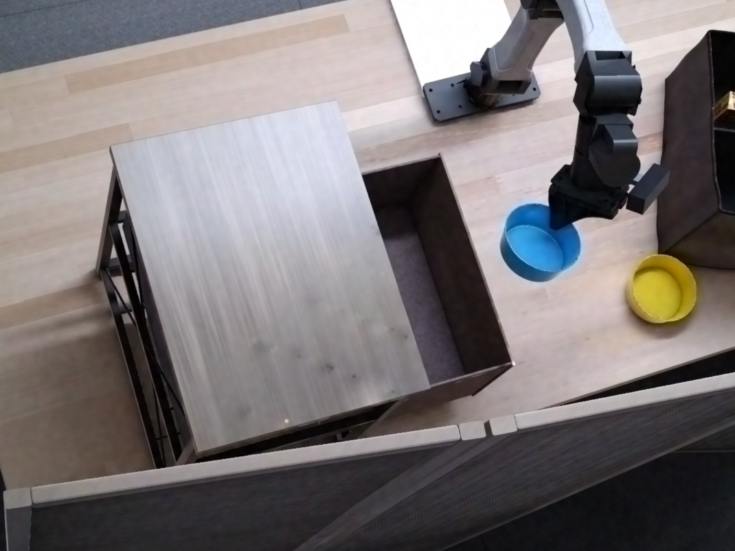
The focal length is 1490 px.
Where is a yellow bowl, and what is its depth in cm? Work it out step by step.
Position in the image: (650, 284)
Edges: (626, 288), (696, 288)
Apparent size = 696 - 626 = 70 px
Actual size ~ 11.7 cm
Depth = focal length * actual size / apparent size = 1490 * 11.7 / 70 = 249.0 cm
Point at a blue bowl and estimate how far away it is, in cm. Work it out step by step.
Position in the image: (527, 226)
Edges: (506, 220), (569, 267)
Apparent size = sqrt((569 - 506)**2 + (267 - 220)**2) = 79 px
Actual size ~ 11.2 cm
Depth = focal length * actual size / apparent size = 1490 * 11.2 / 79 = 211.2 cm
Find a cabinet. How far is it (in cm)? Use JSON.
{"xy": [274, 278], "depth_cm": 186.5}
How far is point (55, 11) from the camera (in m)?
3.23
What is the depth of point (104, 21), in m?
3.26
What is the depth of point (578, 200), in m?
2.09
